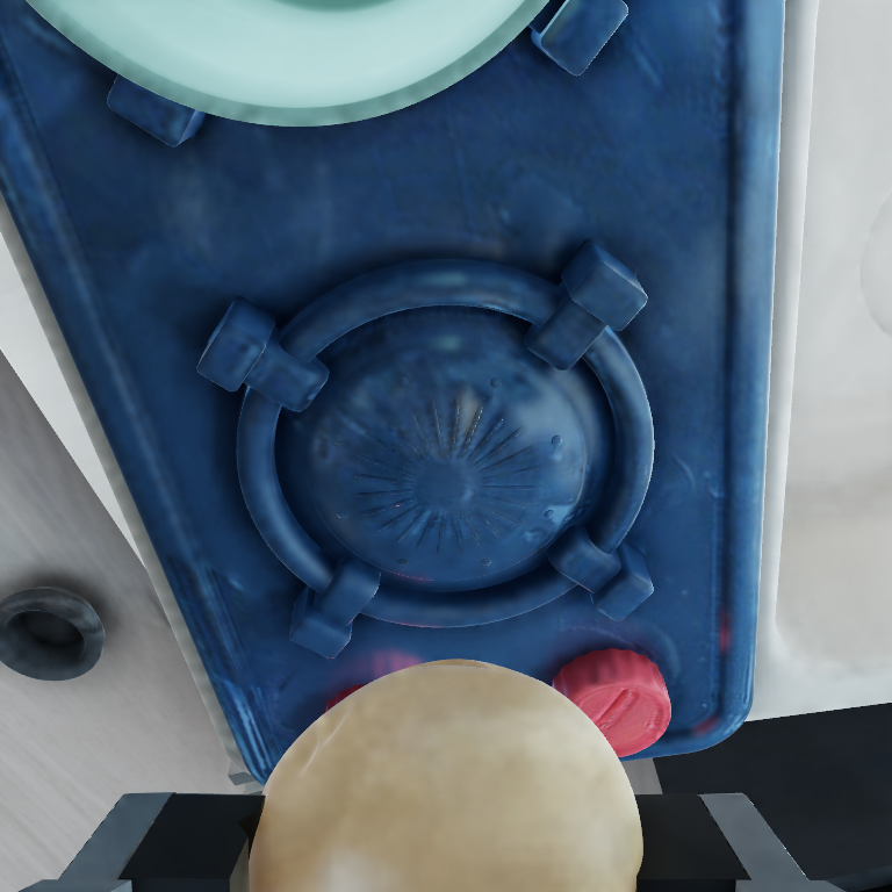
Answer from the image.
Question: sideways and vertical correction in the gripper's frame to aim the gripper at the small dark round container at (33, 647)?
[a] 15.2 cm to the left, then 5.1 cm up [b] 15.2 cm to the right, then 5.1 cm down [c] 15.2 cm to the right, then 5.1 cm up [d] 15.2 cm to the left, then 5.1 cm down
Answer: [d] 15.2 cm to the left, then 5.1 cm down

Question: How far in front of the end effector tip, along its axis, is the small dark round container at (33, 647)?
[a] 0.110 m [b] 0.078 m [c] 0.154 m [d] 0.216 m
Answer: [d] 0.216 m

